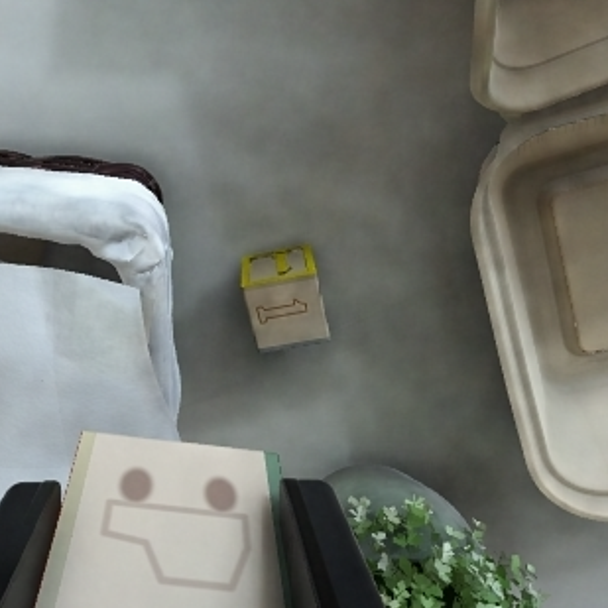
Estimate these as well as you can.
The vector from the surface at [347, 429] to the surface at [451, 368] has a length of six centimetres.
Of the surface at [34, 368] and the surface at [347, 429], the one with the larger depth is the surface at [347, 429].
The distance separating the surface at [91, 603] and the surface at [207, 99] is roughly nineteen centimetres.
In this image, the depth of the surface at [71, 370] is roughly fifteen centimetres.
